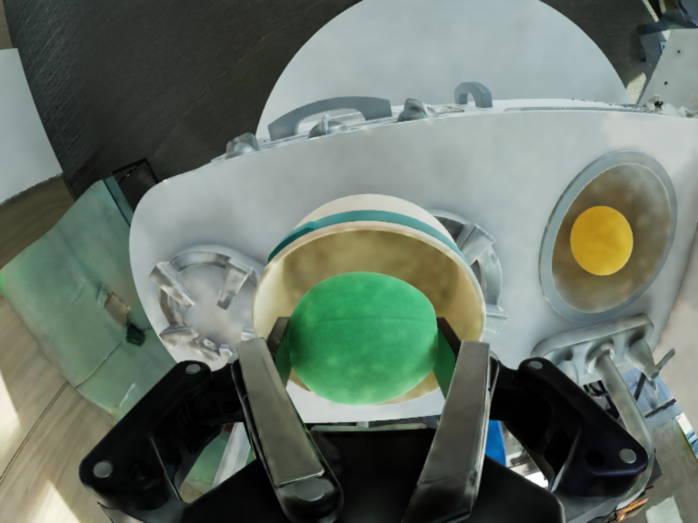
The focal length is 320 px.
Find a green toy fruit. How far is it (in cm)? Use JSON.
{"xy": [358, 360], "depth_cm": 11.5}
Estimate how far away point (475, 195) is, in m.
0.208
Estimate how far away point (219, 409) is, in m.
0.092
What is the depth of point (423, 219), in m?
0.158
